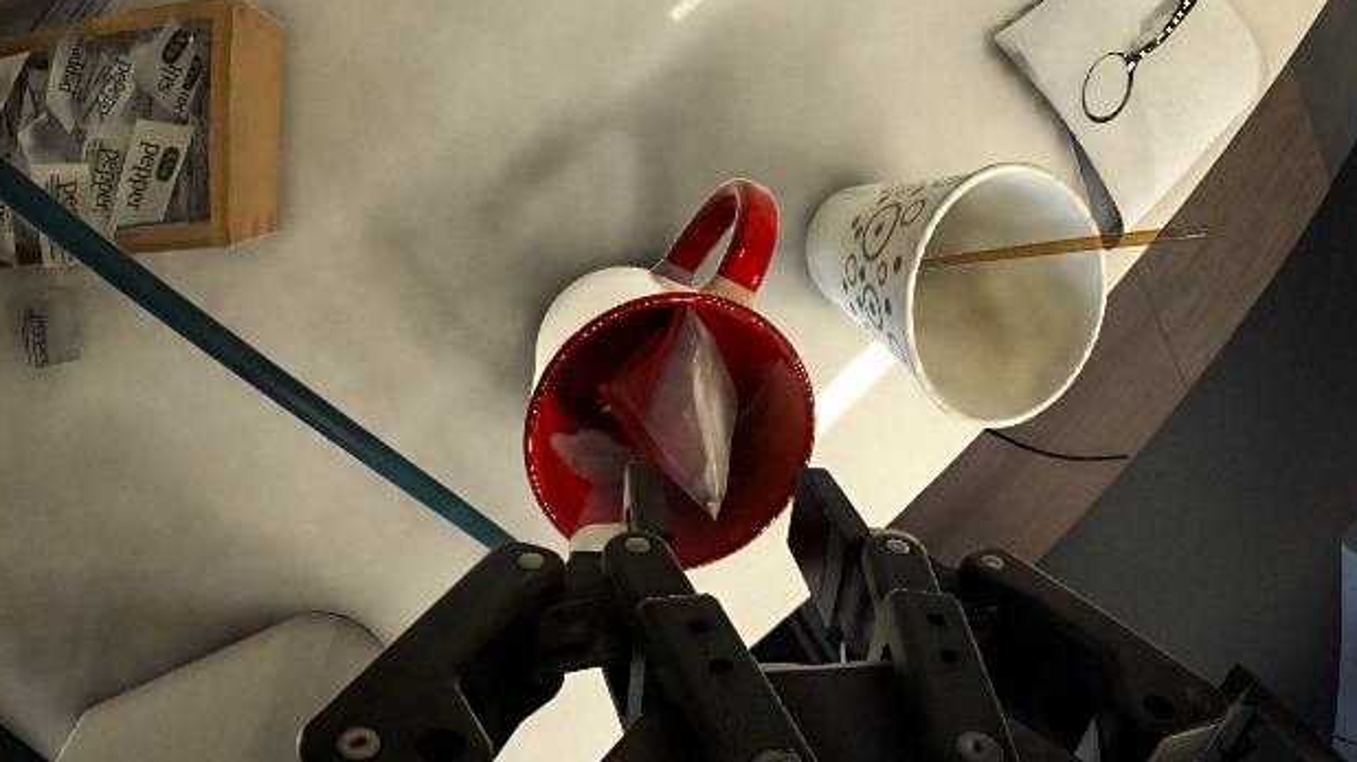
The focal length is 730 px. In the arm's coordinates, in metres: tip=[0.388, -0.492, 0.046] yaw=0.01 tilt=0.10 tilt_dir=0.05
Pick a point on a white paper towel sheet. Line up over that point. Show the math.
White paper towel sheet: at (1180, 88)
Going straight down, the gripper lands at: (656, 396)
Offset right in the picture ≈ 0.313 m
Offset up in the picture ≈ 0.174 m
Picture right, in the arm's axes = (cos(yaw), sin(yaw)) = (cos(0.01), sin(0.01)) = (1.000, 0.010)
Picture up, in the arm's axes = (-sin(yaw), cos(yaw)) = (-0.010, 1.000)
Move = offset right × picture right + offset up × picture up = 0.313 × (1.000, 0.010) + 0.174 × (-0.010, 1.000) = (0.311, 0.177) m
New position = tip + move = (0.388, -0.492) + (0.311, 0.177) = (0.699, -0.315) m
Distance to move = √(0.311² + 0.177²) = 0.358 m
Lined up already (within 0.02 m)? 0.358 ≥ 0.02, so no
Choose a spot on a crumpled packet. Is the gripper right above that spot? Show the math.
Crumpled packet: at (666, 391)
Going straight down, the gripper lands at: (656, 396)
Offset right in the picture ≈ 0.004 m
Offset up in the picture ≈ 0.003 m
Picture right, in the arm's axes = (cos(yaw), sin(yaw)) = (cos(0.01), sin(0.01)) = (1.000, 0.010)
Picture up, in the arm's axes = (-sin(yaw), cos(yaw)) = (-0.010, 1.000)
Move = offset right × picture right + offset up × picture up = 0.004 × (1.000, 0.010) + 0.003 × (-0.010, 1.000) = (0.004, 0.003) m
New position = tip + move = (0.388, -0.492) + (0.004, 0.003) = (0.392, -0.489) m
Distance to move = √(0.004² + 0.003²) = 0.005 m
Lined up (within 0.02 m)? 0.005 < 0.02, so yes
